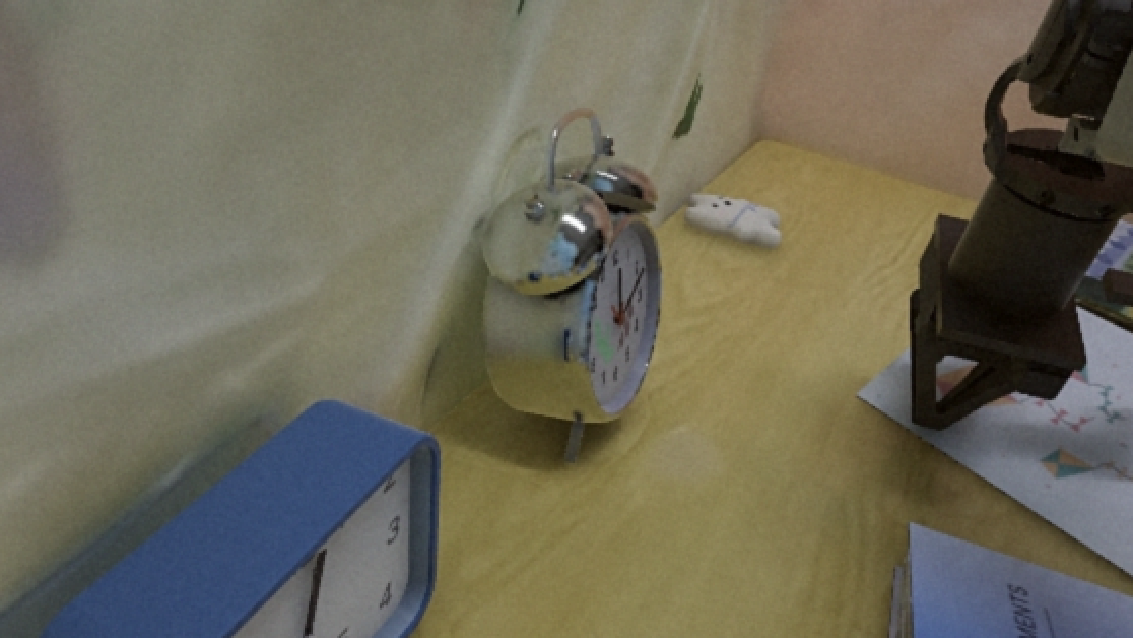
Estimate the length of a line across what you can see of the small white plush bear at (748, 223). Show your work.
Physical size ≈ 7.8 cm
Opposite edges: (688, 203), (781, 234)
Apparent size = √((781 - 688)² + (234 - 203)²) = 98 px
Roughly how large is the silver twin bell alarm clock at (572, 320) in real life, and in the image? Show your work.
Physical size ≈ 16.9 cm
Opposite edges: (572, 109), (572, 462)
Apparent size = 462 - 109 = 353 px
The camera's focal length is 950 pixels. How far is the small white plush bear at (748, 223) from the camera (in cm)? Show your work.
Depth = focal length · physical size / apparent size = 950 · 7.8 / 98 = 75.6 cm
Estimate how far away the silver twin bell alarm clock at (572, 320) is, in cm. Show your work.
Depth = focal length · physical size / apparent size = 950 · 16.9 / 353 = 45.5 cm
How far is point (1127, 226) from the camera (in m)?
0.748
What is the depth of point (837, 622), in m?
0.421
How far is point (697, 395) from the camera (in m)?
0.548
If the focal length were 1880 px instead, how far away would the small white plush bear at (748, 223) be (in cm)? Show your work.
Depth = focal length · physical size / apparent size = 1880 · 7.8 / 98 = 149.6 cm
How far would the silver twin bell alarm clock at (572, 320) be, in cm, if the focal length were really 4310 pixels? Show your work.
Depth = focal length · physical size / apparent size = 4310 · 16.9 / 353 = 206.3 cm
